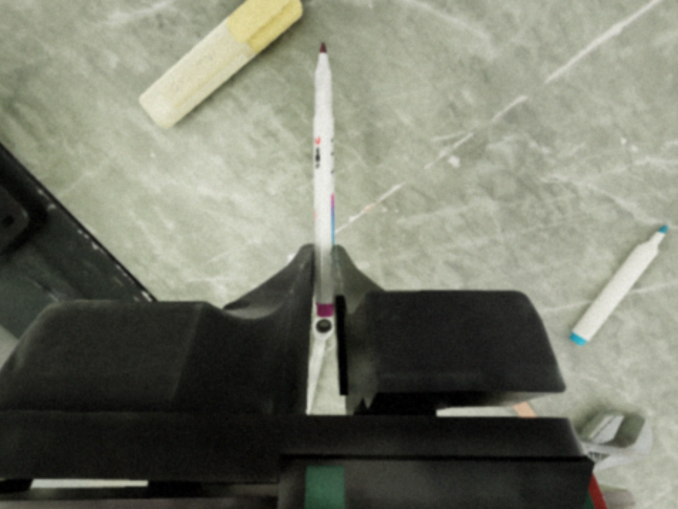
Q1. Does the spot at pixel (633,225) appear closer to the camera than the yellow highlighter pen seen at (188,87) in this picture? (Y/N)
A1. N.

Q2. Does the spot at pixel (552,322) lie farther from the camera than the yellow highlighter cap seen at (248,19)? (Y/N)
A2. Y.

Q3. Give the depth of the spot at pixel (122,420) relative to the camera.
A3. 2.7 cm.

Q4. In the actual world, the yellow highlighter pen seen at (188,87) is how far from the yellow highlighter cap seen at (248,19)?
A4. 5.5 cm.

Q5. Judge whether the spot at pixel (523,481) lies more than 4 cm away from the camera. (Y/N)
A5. N.

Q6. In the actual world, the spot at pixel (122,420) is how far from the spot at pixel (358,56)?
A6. 22.3 cm.

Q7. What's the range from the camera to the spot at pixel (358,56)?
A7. 19.0 cm.

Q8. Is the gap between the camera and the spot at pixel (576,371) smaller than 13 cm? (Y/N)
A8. N.

